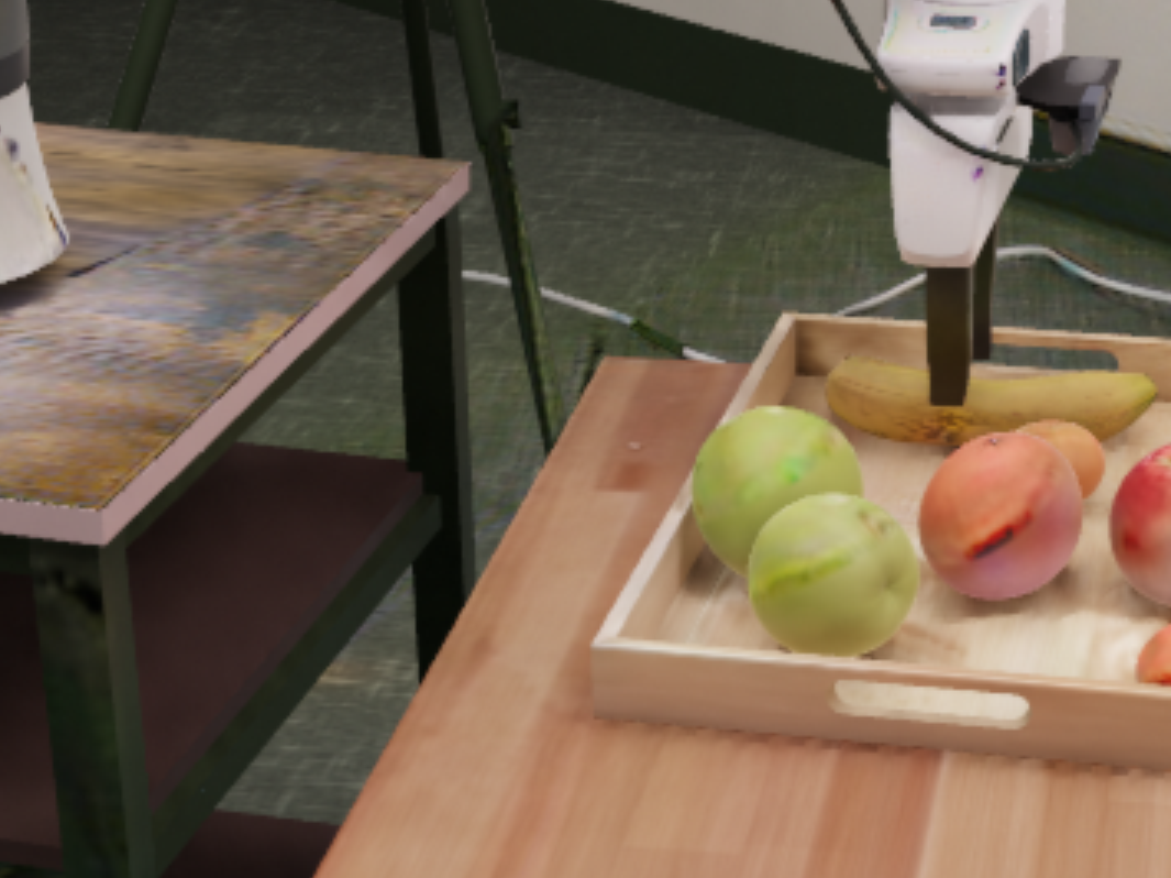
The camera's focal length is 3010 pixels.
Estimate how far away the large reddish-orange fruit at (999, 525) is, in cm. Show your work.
Real size ≈ 7.6 cm
Endpoints: (999, 433), (999, 599)
Size in the image = 599 − 433 = 166 px
Distance = focal length × real size ÷ size in the image = 3010 × 7.6 ÷ 166 = 137.8 cm
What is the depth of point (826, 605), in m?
1.293
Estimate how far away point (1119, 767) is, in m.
1.253
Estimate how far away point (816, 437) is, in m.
1.382
